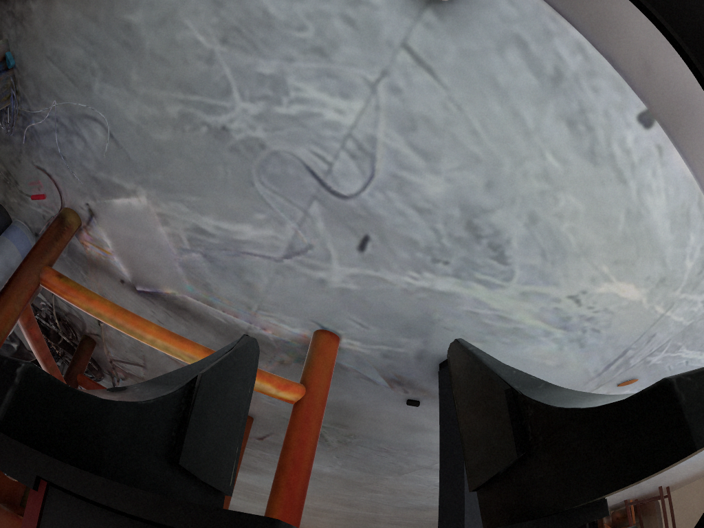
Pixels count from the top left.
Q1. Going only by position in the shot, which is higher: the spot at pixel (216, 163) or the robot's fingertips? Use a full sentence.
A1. The spot at pixel (216, 163) is higher in the shot.

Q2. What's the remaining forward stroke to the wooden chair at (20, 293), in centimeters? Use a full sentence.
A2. The forward offset of the wooden chair at (20, 293) from the gripper's fingertips along the approach axis is 8.3 centimeters.

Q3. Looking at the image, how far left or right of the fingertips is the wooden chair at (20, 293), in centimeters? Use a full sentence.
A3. The horizontal offset in the image from the tool tip to the wooden chair at (20, 293) is 36.6 centimeters to the left.

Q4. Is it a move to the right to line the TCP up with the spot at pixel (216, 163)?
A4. no

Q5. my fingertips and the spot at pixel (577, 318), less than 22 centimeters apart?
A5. no

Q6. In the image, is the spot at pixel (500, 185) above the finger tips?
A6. Yes.

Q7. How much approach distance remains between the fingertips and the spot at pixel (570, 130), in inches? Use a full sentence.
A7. For the fingertips to be even with the spot at pixel (570, 130), the arm must advance 6.7 inches.

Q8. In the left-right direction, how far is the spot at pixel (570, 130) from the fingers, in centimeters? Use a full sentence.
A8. Measured left/right from the fingertips, the spot at pixel (570, 130) sits 18.1 centimeters to the right.

